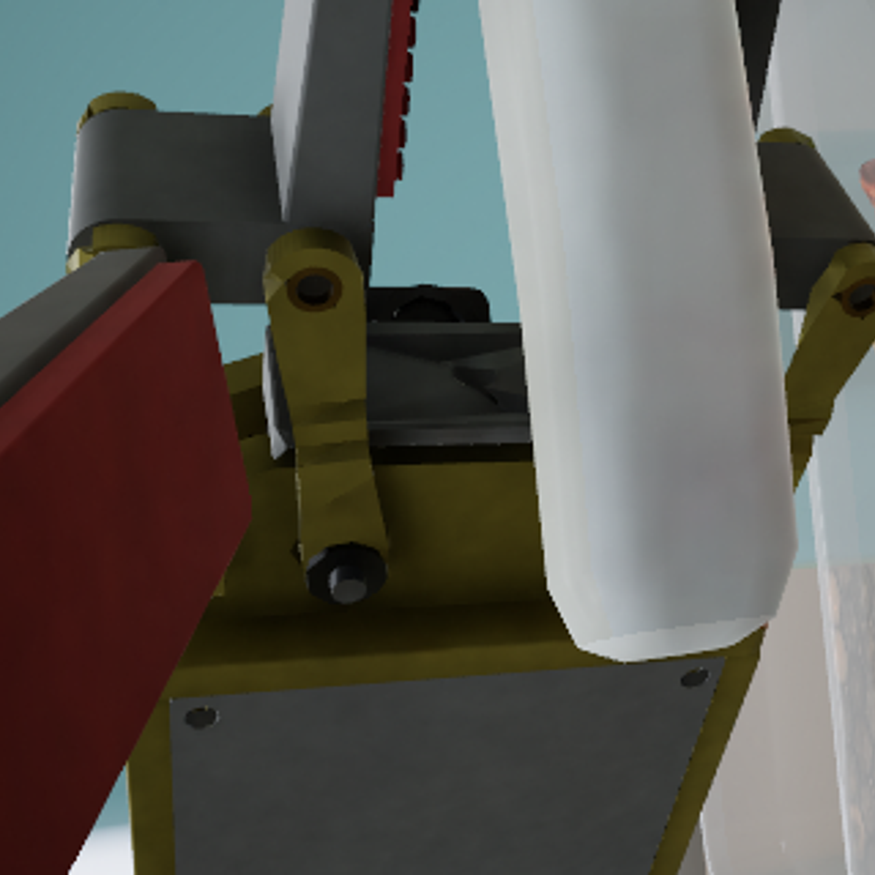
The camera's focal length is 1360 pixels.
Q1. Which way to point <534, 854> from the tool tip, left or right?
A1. left

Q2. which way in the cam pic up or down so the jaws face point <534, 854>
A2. down

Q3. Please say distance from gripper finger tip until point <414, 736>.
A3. ~0.107 meters

